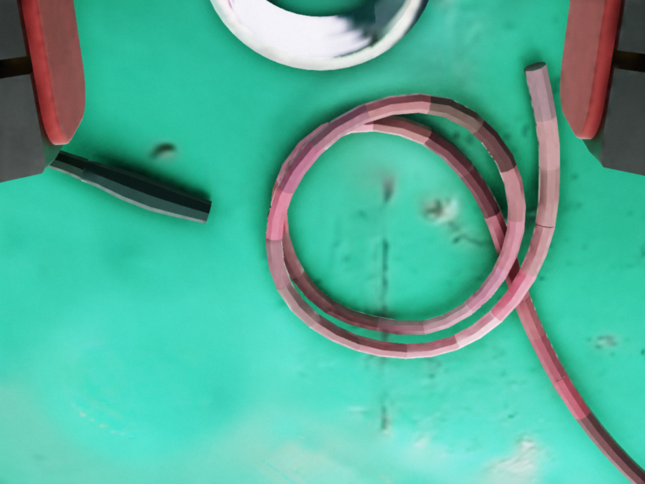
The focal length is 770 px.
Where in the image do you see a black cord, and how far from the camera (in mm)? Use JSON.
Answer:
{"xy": [147, 193], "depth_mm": 207}

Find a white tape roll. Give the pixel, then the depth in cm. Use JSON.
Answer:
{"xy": [280, 34], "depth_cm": 18.4}

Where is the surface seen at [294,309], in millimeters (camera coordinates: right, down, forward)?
(-8, 19, 220)

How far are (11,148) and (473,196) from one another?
0.126 metres

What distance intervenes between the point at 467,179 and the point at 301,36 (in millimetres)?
60

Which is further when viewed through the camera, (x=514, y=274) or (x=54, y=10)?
(x=514, y=274)

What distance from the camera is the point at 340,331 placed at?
226mm

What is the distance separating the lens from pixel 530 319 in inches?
9.07

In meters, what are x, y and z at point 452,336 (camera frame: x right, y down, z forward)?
(0.038, 0.028, 0.229)

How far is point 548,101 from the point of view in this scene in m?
0.199

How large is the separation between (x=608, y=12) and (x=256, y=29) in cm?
8.2

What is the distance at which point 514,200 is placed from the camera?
20.7cm

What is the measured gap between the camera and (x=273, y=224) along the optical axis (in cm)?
20.8

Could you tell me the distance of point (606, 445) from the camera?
0.242m

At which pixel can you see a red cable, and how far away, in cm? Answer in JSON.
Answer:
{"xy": [381, 115], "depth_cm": 19.4}

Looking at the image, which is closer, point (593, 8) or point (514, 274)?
point (593, 8)

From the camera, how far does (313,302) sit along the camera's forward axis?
0.228 metres

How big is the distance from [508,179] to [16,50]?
12.8 centimetres

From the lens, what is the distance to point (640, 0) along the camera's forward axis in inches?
4.81

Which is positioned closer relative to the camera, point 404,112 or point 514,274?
point 404,112
